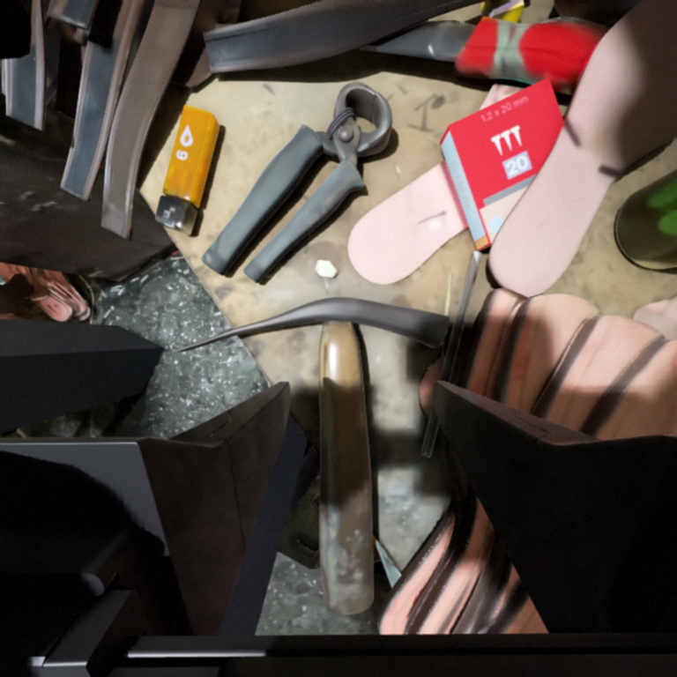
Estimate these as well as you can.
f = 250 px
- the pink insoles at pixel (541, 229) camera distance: 15 centimeters.
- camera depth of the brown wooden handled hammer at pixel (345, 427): 15 centimeters.
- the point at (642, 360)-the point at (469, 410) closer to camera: The point at (469, 410).
